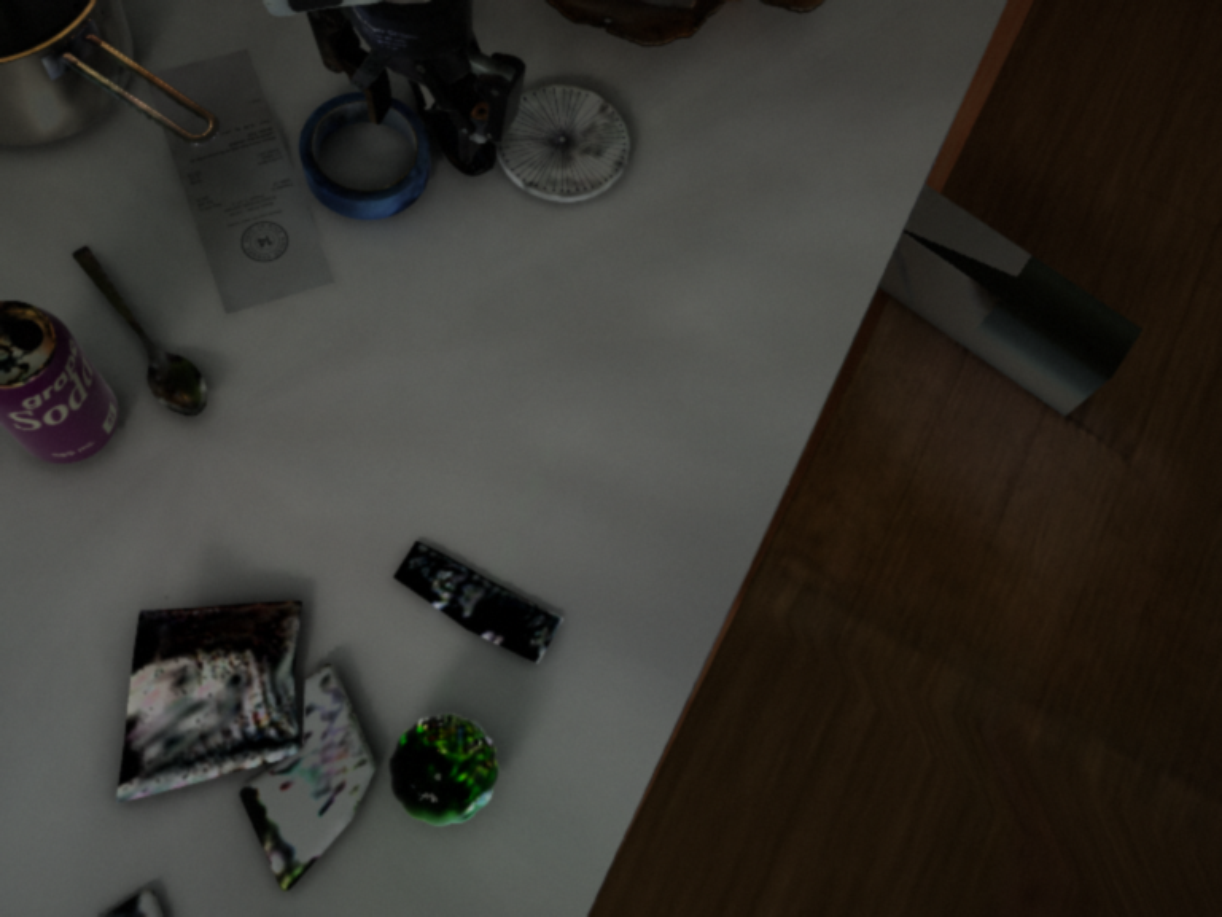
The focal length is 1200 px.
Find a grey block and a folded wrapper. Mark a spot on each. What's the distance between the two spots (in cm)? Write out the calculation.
Grey block: at (958, 273), depth ≈ 162.4 cm
Folded wrapper: at (303, 798), depth ≈ 73.3 cm
Difference in the image plane ≈ 80.3 cm
Depth difference = 162.4 - 73.3 = 89.1 cm
Straight-line distance = sqrt(difference in the image plane^2 + depth difference^2) = sqrt(80.3^2 + 89.1^2) = 119.9 cm
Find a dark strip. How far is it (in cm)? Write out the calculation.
Pixel: (484, 605)
Edges: (402, 563), (550, 642)
Apparent span = sqrt((550 - 402)^2 + (642 - 563)^2) = 168 px
Physical span ≈ 11.1 cm
Distance from the camera = focal length * physical span / apparent span = 1200 * 11.1 / 168 = 79.3 cm
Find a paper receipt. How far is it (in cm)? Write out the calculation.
Pixel: (237, 204)
Edges: (186, 197), (289, 162)
Apparent span = sqrt((289 - 186)^2 + (197 - 162)^2) = 109 px
Physical span ≈ 7.9 cm
Distance from the camera = focal length * physical span / apparent span = 1200 * 7.9 / 109 = 87.0 cm
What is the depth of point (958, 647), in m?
1.588
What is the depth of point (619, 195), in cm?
91.7
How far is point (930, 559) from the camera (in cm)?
162.5
